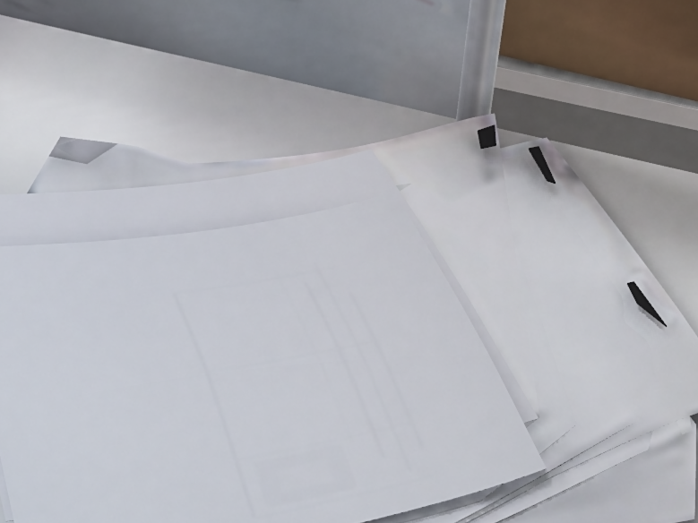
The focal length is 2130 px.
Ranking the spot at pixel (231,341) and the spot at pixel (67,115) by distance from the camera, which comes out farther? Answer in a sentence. It's the spot at pixel (67,115).
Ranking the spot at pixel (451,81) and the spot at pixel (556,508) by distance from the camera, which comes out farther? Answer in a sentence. It's the spot at pixel (451,81).
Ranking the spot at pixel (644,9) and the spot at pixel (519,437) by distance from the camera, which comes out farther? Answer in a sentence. It's the spot at pixel (644,9).
